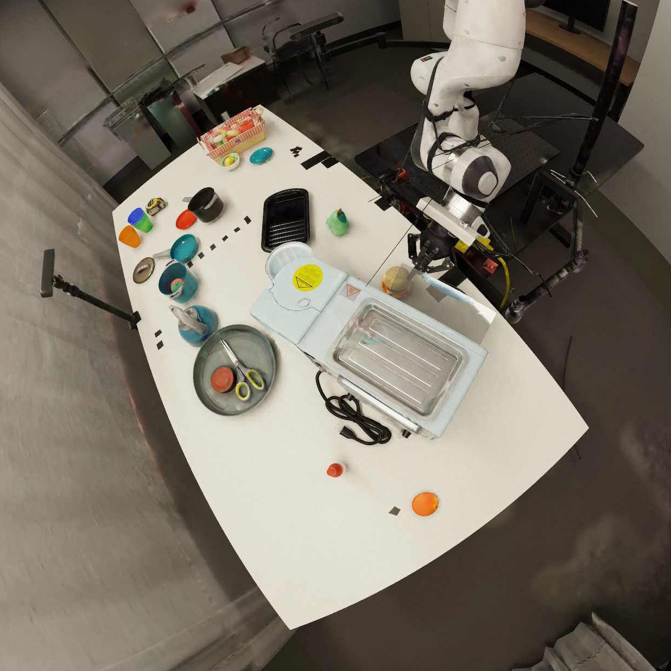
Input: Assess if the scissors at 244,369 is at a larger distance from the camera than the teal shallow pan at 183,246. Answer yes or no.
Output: no
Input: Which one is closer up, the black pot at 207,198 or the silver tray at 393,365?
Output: the silver tray
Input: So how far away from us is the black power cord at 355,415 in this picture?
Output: 0.750 m
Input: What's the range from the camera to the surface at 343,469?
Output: 0.677 m
